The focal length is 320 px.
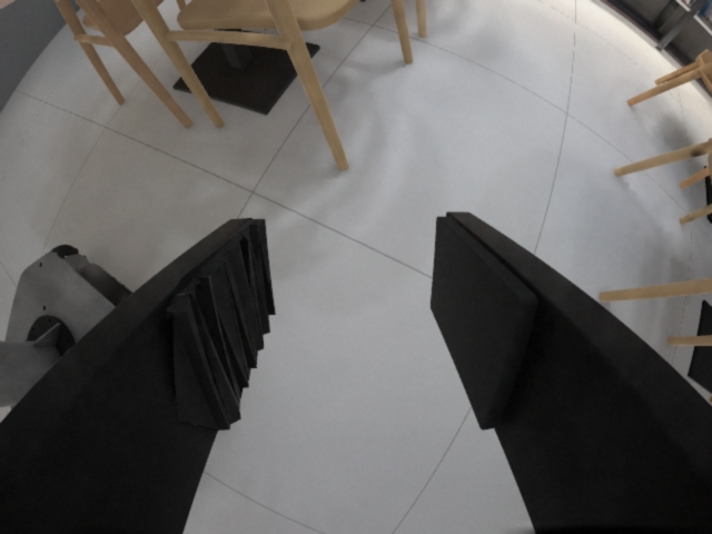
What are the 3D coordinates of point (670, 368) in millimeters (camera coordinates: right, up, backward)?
(32, -10, -20)

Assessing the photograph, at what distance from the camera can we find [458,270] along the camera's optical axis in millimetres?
63

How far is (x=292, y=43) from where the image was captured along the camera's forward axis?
17.99 inches

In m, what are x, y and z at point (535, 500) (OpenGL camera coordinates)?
(0.025, -0.033, -0.031)

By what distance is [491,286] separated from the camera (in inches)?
1.86

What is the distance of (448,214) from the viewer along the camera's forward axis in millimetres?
78

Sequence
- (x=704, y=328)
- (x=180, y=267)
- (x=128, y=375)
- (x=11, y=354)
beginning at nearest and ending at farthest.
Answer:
(x=128, y=375)
(x=180, y=267)
(x=11, y=354)
(x=704, y=328)

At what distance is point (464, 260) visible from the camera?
0.060 metres

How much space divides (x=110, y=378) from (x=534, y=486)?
0.055 meters

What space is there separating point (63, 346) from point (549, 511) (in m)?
0.793

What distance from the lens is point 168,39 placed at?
48.5 centimetres

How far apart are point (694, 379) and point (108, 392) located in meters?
1.614

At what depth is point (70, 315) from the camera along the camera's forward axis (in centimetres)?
48.3

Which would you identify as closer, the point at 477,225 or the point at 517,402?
the point at 517,402

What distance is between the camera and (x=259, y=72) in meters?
0.898

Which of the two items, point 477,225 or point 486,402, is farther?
point 477,225
